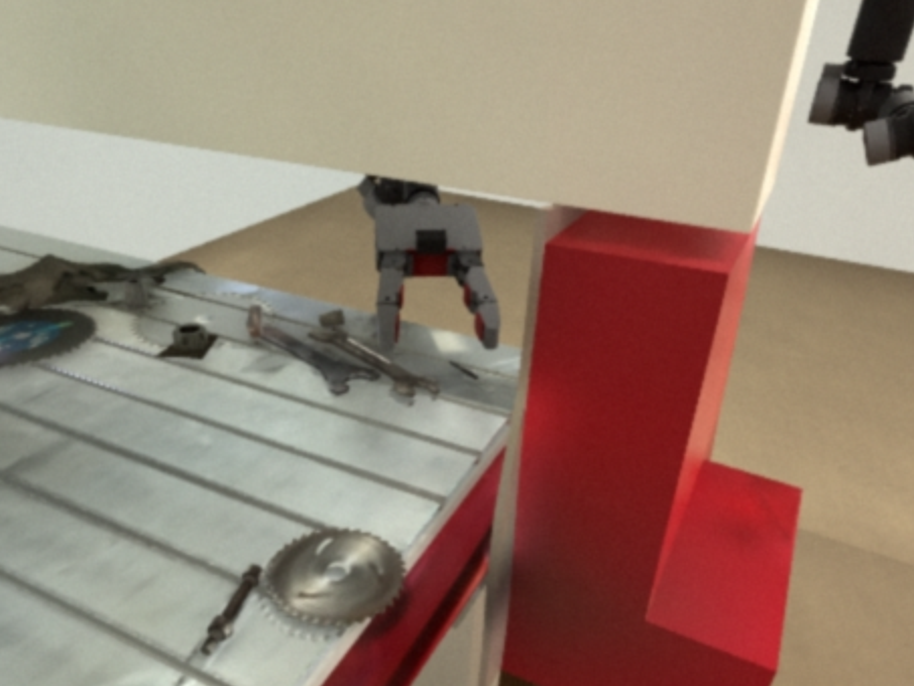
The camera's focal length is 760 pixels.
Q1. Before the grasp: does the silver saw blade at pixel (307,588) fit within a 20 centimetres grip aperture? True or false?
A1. true

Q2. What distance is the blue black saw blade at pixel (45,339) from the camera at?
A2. approx. 101.2 centimetres

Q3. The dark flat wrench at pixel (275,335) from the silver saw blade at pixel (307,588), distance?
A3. approx. 48.3 centimetres

